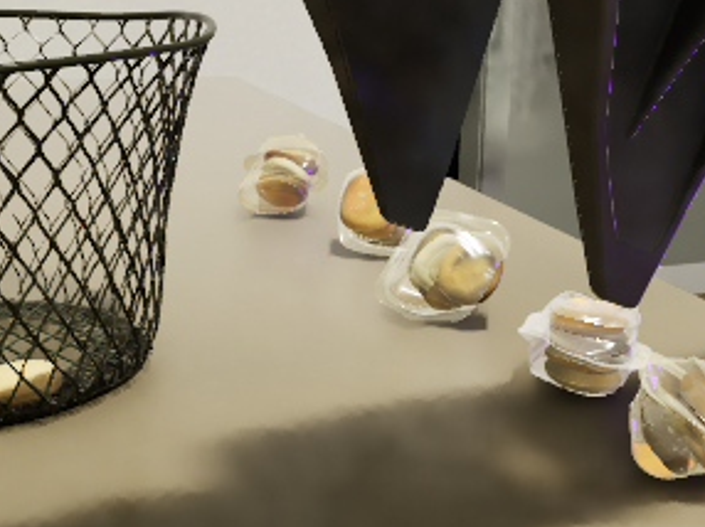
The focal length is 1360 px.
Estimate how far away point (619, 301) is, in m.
0.254
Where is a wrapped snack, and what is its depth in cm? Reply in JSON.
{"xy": [696, 410], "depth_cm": 35.7}
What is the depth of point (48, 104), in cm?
90.1
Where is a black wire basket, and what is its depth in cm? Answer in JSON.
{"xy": [107, 368], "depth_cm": 42.2}
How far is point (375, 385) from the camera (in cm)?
42.8
